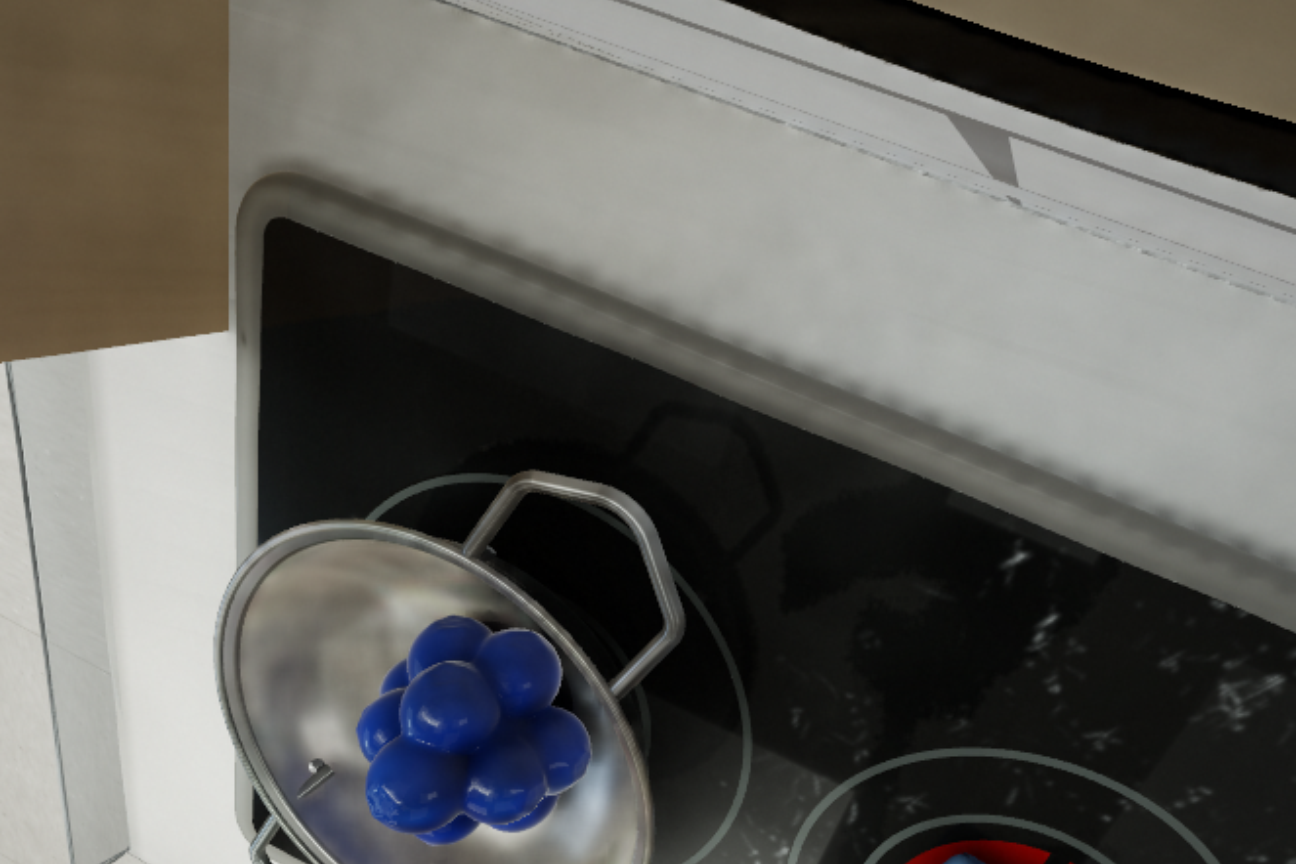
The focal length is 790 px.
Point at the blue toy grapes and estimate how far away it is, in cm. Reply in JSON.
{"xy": [487, 745], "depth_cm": 15.2}
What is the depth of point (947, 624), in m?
0.141
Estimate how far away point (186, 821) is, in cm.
25.0
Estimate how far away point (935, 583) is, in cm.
13.9
